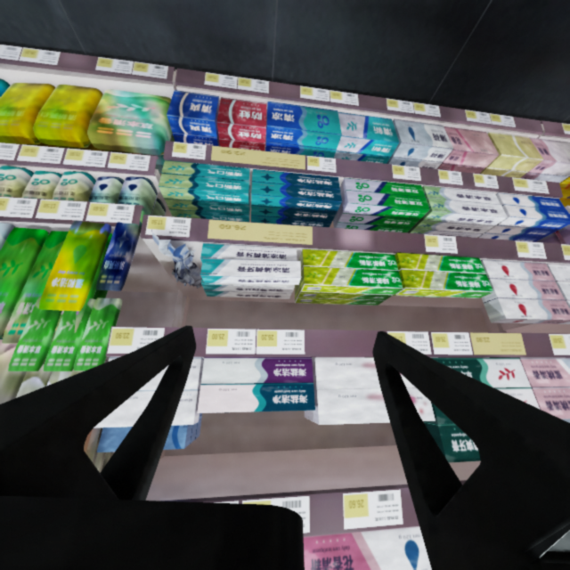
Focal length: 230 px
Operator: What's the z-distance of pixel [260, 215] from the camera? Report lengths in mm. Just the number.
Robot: 648
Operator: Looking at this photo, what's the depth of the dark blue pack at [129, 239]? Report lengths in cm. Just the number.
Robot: 47.3
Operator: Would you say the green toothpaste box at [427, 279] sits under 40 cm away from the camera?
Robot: no
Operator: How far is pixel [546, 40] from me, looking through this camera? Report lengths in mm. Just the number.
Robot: 716
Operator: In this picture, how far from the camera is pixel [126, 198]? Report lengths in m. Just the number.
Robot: 0.525
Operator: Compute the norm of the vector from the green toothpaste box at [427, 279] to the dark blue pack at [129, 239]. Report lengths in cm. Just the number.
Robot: 64.7
